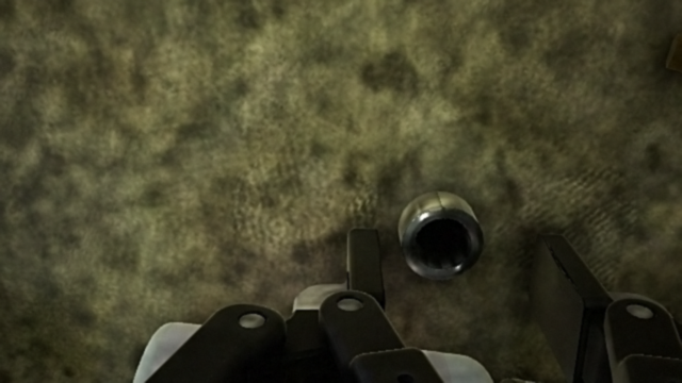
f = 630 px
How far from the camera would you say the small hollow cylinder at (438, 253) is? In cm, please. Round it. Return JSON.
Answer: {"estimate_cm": 16}
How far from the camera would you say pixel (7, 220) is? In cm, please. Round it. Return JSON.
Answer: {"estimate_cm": 17}
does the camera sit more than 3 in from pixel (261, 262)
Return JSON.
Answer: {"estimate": true}
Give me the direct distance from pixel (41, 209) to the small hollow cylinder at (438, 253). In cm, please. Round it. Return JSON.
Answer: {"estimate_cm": 10}
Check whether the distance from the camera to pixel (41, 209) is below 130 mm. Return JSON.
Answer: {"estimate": false}
